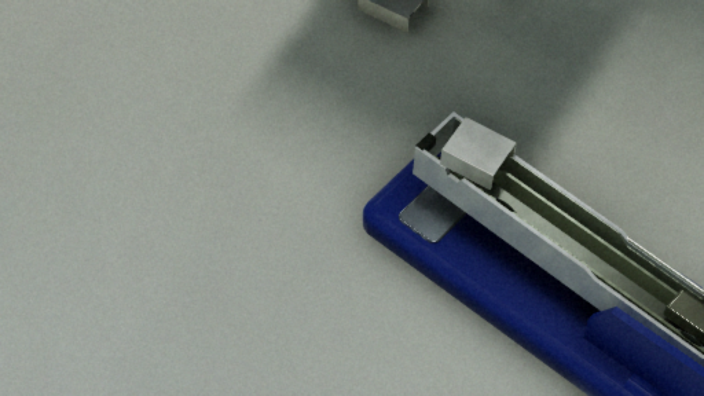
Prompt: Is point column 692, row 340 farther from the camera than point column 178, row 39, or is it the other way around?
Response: Point column 178, row 39.

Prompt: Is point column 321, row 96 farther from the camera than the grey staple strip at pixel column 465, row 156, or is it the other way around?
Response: Point column 321, row 96.

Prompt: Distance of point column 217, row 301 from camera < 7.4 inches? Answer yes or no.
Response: No.

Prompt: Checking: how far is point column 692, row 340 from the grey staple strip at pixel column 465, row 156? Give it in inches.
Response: 2.7 inches.

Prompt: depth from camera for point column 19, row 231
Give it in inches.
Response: 14.4 inches.

